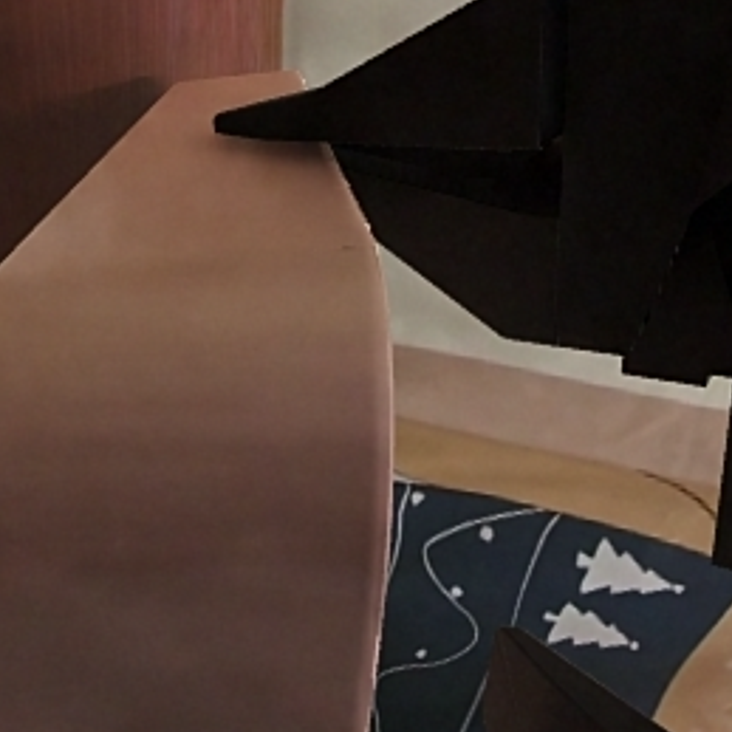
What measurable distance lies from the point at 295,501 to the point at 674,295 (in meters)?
0.10

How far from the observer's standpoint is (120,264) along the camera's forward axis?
0.281ft

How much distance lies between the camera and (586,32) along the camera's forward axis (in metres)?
0.10

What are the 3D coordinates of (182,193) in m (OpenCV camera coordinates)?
(-0.027, -0.025, 0.115)

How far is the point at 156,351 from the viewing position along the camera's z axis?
76 mm

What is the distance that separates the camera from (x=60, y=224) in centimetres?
10.3

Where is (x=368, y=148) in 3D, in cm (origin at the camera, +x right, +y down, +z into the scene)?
(-0.1, -4.3, 16.4)

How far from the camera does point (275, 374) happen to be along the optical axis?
0.245 ft

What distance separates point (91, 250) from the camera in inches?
3.59

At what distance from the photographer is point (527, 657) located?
0.10 metres

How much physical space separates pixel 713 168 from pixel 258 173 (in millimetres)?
61

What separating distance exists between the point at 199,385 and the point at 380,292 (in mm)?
19

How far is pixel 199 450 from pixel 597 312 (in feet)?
0.21

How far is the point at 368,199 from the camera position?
0.14m

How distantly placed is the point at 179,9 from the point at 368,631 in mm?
287

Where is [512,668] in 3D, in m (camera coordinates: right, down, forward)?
(0.016, 0.035, 0.103)

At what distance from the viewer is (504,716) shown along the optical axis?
105 mm

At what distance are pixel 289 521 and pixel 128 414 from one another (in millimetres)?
17
